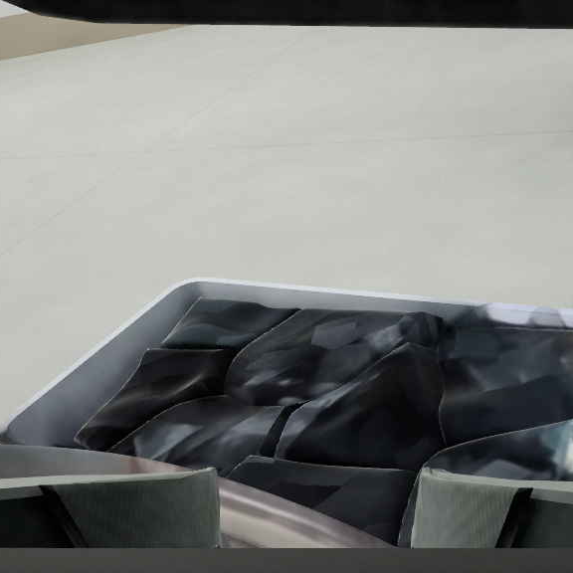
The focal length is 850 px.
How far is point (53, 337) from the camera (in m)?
0.72
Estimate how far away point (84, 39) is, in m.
1.91
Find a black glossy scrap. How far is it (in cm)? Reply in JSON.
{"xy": [322, 365], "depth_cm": 51.9}
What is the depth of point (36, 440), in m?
0.52
